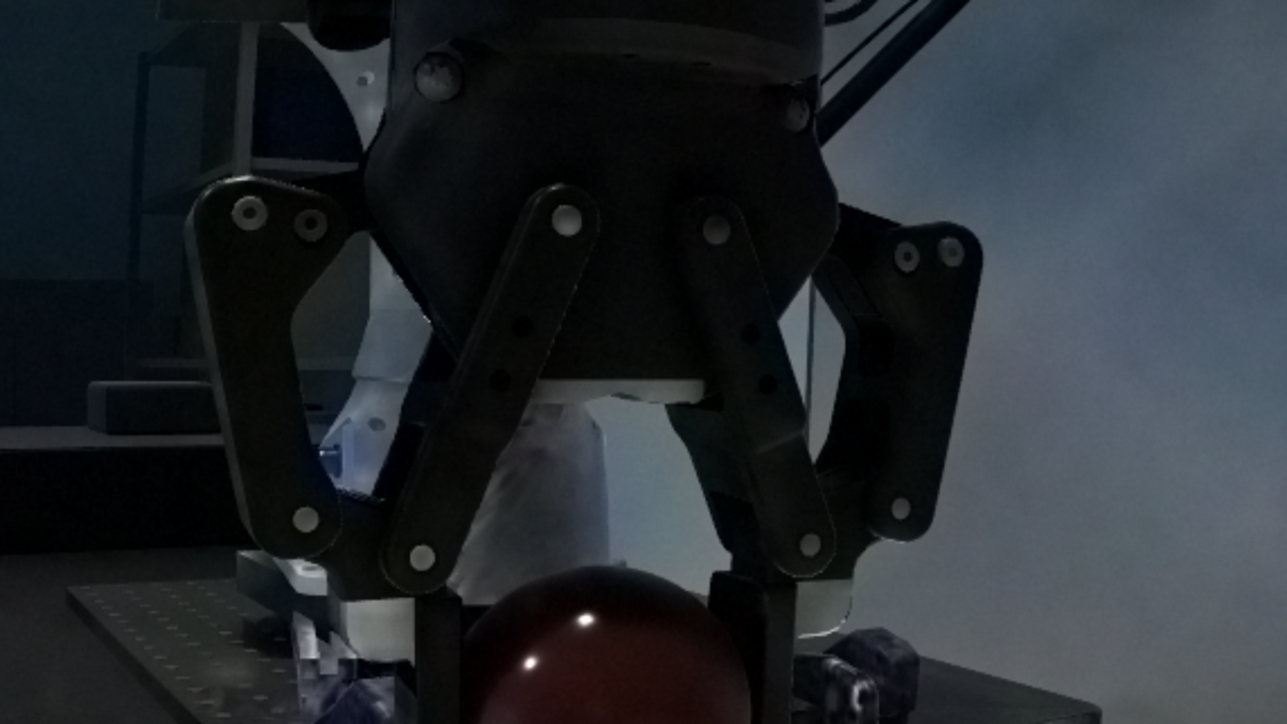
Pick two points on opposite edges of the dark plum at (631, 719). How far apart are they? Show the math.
Physical size ≈ 4.9 cm
Endpoints: (462, 716), (750, 722)
Size in the image = sqrt((750 - 462)^2 + (722 - 716)^2) = 288 px
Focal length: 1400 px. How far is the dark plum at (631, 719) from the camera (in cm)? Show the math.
Distance from the camera = focal length * physical size / size in the image = 1400 * 4.9 / 288 = 23.8 cm
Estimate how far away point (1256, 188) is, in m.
1.331
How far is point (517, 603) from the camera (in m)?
0.235
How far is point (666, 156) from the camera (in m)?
0.225
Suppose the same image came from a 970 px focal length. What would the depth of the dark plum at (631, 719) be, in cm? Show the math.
Distance from the camera = focal length * physical size / size in the image = 970 * 4.9 / 288 = 16.5 cm
